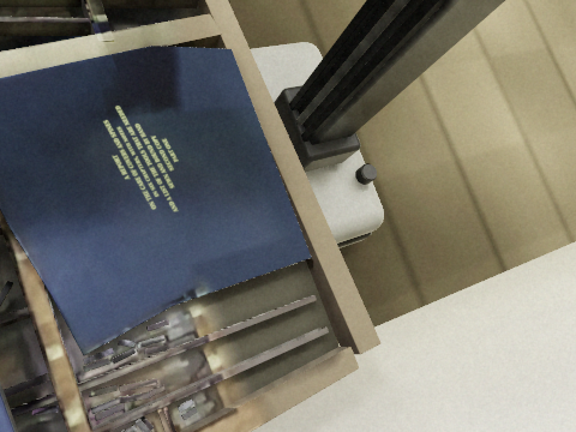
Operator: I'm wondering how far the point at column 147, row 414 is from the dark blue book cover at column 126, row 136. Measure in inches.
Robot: Estimated: 9.0 in.
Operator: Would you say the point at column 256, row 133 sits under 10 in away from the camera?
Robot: no
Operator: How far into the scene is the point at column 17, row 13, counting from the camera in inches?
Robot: Close to 17.0 in.
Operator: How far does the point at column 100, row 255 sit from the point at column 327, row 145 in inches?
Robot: Best guess: 25.4 in.
